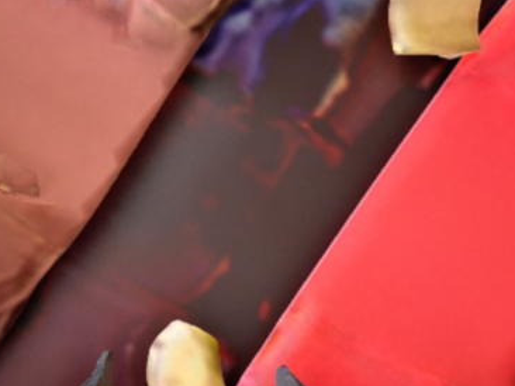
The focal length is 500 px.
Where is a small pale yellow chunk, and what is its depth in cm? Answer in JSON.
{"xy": [172, 357], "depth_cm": 9.6}
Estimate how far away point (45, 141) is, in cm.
10.3
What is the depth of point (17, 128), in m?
0.103
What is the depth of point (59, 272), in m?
0.105
